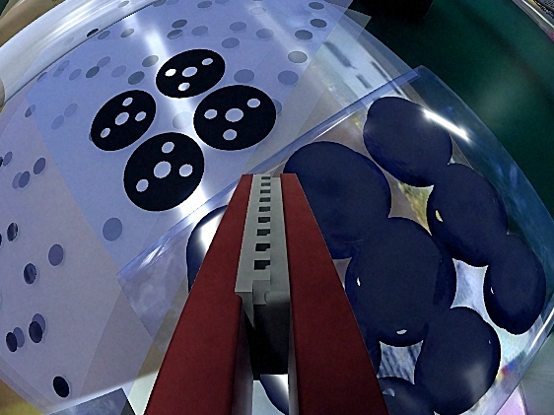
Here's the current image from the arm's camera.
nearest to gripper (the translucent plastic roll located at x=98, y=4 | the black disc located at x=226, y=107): black disc
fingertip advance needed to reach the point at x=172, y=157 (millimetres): 77
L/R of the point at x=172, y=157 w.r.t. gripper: left
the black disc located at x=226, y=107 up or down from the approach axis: up
